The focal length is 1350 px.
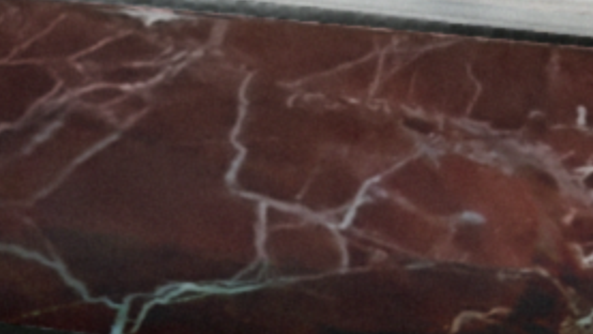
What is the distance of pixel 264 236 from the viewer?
1.604ft

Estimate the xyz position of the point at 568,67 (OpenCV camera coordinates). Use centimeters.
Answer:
(10.8, -3.9, 53.4)

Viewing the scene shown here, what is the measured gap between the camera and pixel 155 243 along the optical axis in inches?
19.16

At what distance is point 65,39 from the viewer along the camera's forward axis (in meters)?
0.54

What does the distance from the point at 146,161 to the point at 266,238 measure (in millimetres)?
56

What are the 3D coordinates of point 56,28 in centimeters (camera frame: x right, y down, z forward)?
(-9.5, -5.5, 54.0)

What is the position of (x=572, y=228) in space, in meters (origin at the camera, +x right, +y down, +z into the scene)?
(0.101, 0.022, 0.493)

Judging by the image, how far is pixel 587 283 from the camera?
480mm

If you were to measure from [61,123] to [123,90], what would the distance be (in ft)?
0.09

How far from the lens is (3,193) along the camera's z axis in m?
0.50

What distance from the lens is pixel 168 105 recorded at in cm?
52.0

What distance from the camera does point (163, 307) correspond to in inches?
18.59

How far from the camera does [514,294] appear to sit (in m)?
0.48

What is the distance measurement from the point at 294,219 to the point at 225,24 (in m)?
0.10

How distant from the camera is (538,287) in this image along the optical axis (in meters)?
0.48
